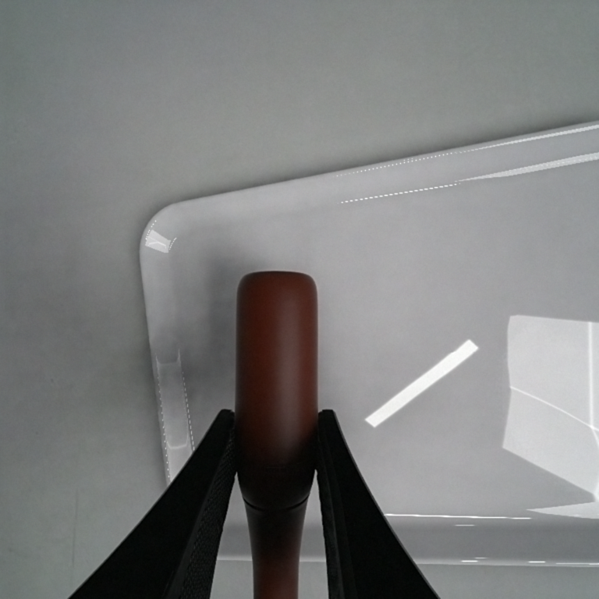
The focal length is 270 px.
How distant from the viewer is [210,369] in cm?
15.4

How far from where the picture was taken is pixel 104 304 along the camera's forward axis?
169mm

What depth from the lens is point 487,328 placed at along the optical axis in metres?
0.131

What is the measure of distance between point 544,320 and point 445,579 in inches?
5.49

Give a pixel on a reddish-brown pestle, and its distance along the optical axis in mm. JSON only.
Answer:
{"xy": [281, 362], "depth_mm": 89}

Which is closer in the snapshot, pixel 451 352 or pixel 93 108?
pixel 451 352

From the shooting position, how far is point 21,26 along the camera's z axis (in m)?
0.177

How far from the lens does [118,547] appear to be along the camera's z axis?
0.197 feet

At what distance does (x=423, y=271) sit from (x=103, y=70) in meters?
0.223

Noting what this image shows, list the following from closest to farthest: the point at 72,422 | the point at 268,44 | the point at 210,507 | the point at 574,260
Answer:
1. the point at 210,507
2. the point at 574,260
3. the point at 268,44
4. the point at 72,422

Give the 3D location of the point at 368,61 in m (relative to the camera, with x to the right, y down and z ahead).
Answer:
(0.036, -0.125, 0.144)

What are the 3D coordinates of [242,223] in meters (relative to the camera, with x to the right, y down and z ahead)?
(-0.031, -0.042, 0.150)

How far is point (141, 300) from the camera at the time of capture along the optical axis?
165 mm

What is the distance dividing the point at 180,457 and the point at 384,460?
0.359ft

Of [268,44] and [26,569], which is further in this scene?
[26,569]

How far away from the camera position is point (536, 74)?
0.132m

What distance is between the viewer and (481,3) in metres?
0.136

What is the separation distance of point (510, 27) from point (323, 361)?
0.189 meters
